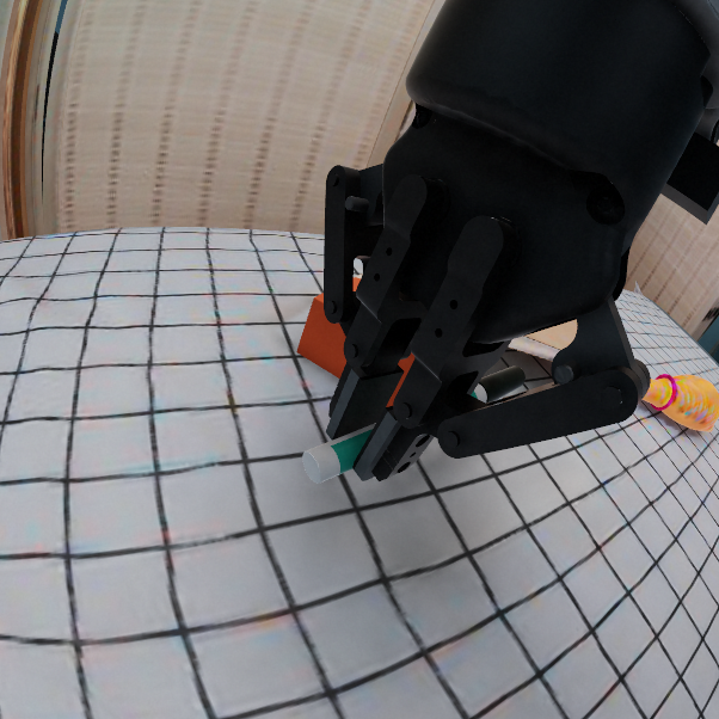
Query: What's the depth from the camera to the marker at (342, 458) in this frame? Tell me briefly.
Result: I'd say 142 millimetres.
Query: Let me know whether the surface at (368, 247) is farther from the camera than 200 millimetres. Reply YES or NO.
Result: NO
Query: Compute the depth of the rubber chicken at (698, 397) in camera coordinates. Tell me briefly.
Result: Roughly 315 millimetres from the viewpoint.
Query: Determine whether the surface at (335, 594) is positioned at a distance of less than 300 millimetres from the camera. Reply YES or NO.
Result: YES
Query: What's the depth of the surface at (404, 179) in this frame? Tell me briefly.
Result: Depth: 98 millimetres.
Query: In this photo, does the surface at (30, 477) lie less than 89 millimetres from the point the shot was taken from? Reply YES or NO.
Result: NO
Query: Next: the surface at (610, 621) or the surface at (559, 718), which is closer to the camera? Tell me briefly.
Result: the surface at (559, 718)
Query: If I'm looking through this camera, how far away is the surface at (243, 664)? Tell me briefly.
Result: About 110 millimetres.
